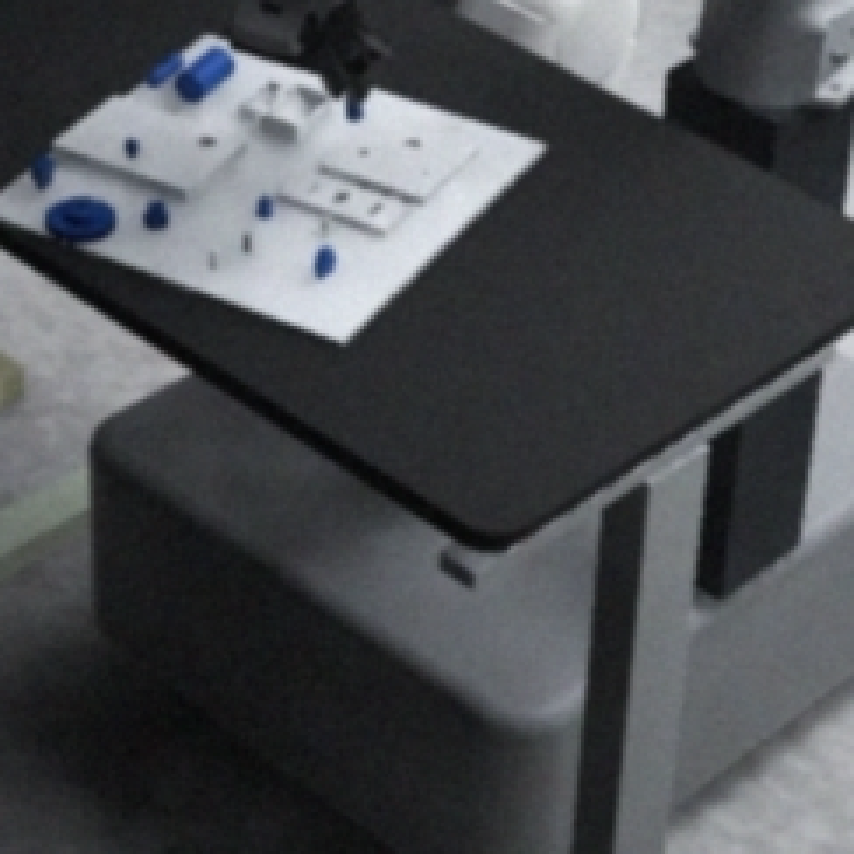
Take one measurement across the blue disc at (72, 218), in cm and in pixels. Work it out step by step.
True size: about 6.2 cm
Opposite edges: (45, 218), (114, 218)
Size in the image = 114 - 45 = 69 px
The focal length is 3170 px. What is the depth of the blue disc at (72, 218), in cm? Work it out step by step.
Distance from the camera = focal length * true size / size in the image = 3170 * 6.2 / 69 = 284.8 cm
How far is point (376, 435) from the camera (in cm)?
263.1
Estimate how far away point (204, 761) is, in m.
3.649
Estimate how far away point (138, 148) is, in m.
2.930
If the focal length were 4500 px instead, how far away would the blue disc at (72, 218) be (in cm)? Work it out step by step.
Distance from the camera = focal length * true size / size in the image = 4500 * 6.2 / 69 = 404.3 cm
